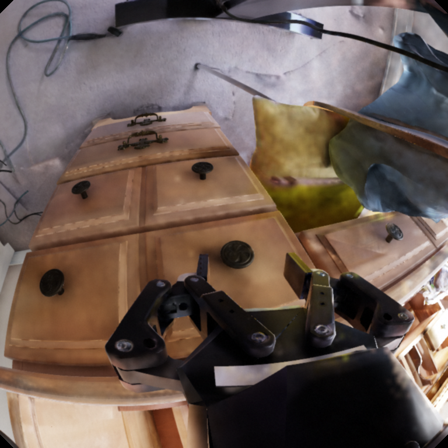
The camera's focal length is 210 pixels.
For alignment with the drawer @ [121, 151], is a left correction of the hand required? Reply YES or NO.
YES.
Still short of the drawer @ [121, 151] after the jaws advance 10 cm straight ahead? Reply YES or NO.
YES.
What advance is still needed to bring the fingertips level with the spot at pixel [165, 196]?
12.3 cm.
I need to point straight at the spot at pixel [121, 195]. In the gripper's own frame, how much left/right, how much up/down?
Left 15.5 cm, up 4.2 cm.
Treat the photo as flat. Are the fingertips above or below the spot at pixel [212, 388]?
Above.
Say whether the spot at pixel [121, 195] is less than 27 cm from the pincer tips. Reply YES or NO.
YES.
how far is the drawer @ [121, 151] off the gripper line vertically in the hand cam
Up 11.7 cm.
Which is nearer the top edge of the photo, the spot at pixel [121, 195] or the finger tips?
The spot at pixel [121, 195].
